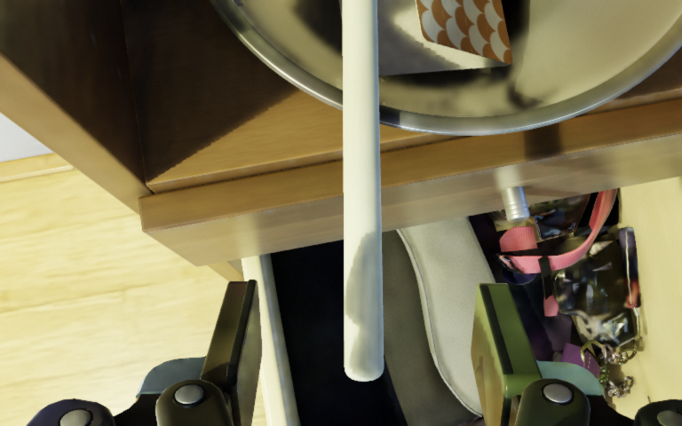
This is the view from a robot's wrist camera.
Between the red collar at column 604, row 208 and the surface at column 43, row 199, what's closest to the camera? the red collar at column 604, row 208
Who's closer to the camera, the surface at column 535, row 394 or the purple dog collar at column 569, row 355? the surface at column 535, row 394
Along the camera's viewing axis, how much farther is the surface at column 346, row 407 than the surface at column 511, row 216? 169 millimeters
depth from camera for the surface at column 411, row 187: 329 millimeters
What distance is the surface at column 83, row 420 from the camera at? 125 millimeters
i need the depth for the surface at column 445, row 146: 322 millimeters
